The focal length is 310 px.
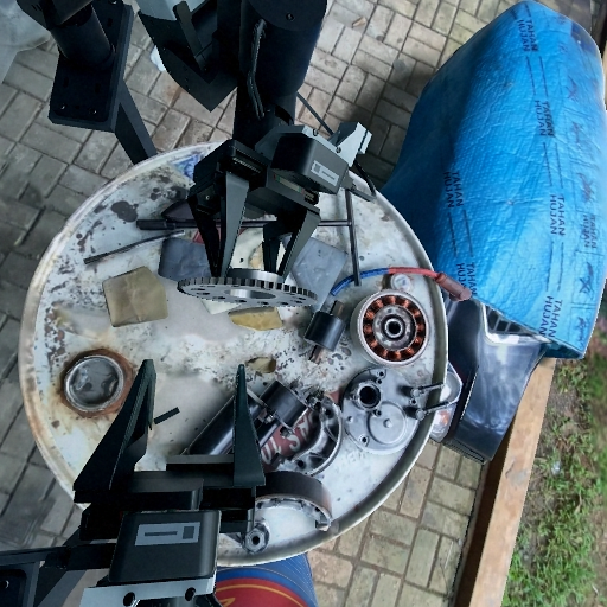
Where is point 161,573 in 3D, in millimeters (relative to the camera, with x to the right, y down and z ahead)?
(-57, 109, 124)

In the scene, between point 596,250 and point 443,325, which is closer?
point 443,325

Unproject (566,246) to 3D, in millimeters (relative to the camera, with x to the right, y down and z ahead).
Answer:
(657, -144, 767)

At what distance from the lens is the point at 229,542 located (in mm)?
380

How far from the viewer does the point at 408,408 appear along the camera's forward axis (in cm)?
43.0

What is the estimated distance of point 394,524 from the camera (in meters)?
1.245

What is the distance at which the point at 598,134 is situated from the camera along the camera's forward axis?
0.929m

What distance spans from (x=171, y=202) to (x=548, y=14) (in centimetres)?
131.1

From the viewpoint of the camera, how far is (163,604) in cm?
18.1

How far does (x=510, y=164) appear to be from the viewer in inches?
32.75

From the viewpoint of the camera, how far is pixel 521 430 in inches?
50.15

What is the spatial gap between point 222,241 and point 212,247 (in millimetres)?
18

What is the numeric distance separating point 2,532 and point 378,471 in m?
1.426

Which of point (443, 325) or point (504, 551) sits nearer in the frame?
point (443, 325)

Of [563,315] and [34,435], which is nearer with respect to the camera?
[34,435]

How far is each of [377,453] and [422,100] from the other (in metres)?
1.341

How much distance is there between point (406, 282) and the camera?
46.3 cm
